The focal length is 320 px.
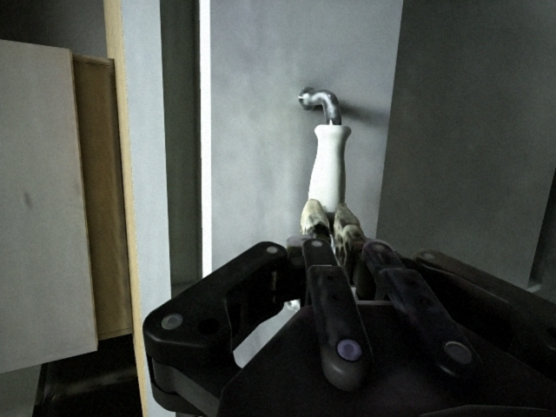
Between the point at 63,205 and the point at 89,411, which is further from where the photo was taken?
the point at 89,411

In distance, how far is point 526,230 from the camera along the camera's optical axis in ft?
2.137

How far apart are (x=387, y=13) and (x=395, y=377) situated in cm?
20.7

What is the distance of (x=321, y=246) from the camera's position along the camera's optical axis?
0.413 feet

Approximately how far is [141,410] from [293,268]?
3.042 ft

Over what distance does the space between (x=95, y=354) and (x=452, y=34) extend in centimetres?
114.2

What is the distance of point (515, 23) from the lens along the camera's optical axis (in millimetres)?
491

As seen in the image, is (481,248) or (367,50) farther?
(481,248)

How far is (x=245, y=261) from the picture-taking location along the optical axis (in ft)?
0.371

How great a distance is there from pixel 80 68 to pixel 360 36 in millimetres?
354

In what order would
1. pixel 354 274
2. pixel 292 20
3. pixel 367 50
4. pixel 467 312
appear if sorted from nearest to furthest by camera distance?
pixel 467 312, pixel 354 274, pixel 292 20, pixel 367 50

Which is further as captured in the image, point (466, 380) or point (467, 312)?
point (467, 312)

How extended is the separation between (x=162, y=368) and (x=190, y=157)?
0.566m

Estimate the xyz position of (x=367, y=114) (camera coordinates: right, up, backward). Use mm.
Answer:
(59, 62, -210)

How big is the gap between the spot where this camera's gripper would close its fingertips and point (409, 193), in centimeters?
32.6

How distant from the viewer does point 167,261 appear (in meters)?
0.297

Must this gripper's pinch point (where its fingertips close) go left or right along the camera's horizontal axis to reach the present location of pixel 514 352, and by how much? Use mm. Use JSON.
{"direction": "right", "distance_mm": 44}

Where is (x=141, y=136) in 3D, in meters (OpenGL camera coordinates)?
(-0.113, 0.059, -0.264)

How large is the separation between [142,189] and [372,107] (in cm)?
19.5

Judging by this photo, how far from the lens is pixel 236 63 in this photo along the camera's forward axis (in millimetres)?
164

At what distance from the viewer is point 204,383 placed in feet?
0.256

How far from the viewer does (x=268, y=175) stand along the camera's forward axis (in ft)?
0.610

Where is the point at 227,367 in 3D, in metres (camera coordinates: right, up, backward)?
(-0.013, -0.041, -0.082)

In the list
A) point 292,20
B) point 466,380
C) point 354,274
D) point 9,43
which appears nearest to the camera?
point 466,380

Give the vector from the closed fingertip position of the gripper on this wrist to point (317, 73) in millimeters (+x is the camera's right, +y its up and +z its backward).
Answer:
(-4, 77, -2)

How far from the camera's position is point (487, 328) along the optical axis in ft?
0.379

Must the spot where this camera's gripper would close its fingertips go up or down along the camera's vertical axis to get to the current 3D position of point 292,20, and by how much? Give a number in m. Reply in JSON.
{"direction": "up", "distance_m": 0.100}
